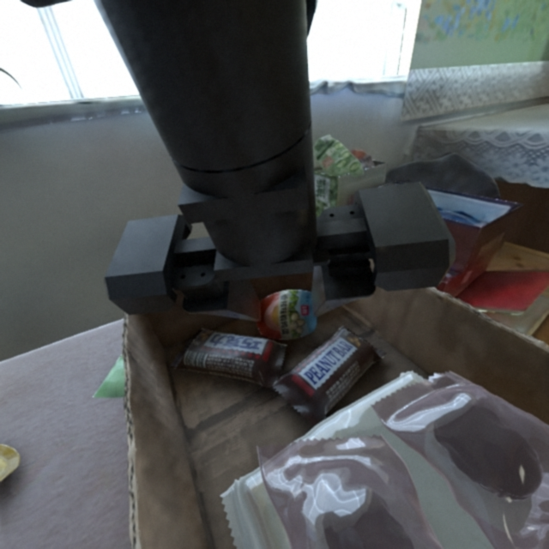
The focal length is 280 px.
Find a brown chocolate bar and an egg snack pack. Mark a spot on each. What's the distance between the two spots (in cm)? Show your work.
Brown chocolate bar: at (316, 384), depth ~ 17.1 cm
Egg snack pack: at (295, 322), depth ~ 21.8 cm
Difference across the image ~ 3.1 cm
Depth difference = 21.8 - 17.1 = 4.7 cm
Distance = sqrt(difference across the image**2 + depth difference**2) = sqrt(3.1**2 + 4.7**2) = 5.6 cm
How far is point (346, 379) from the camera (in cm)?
17.6
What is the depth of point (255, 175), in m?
0.09
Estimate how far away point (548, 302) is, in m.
0.60
